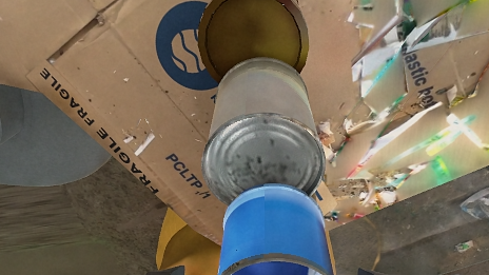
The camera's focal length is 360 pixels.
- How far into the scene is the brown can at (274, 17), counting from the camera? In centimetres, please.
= 26.3
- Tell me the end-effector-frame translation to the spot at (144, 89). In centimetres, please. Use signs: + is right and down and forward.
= [-13.6, -14.3, +19.2]
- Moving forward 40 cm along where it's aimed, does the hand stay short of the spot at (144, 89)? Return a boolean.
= False
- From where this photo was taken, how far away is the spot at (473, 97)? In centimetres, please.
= 40.7
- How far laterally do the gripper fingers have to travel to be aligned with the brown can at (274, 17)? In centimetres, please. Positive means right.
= +0.4
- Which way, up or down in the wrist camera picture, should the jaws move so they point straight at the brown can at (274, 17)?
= up
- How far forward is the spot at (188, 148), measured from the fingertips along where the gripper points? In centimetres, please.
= 23.4
